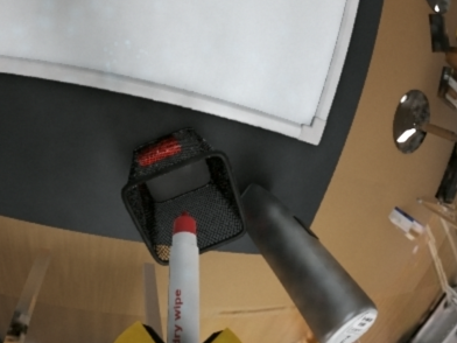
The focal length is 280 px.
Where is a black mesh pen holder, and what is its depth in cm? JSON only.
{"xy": [177, 181], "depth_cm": 31.2}
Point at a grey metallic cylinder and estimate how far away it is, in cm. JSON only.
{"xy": [295, 264], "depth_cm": 21.0}
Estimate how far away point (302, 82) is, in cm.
28.8
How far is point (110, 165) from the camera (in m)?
0.29
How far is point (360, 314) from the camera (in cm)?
15.0
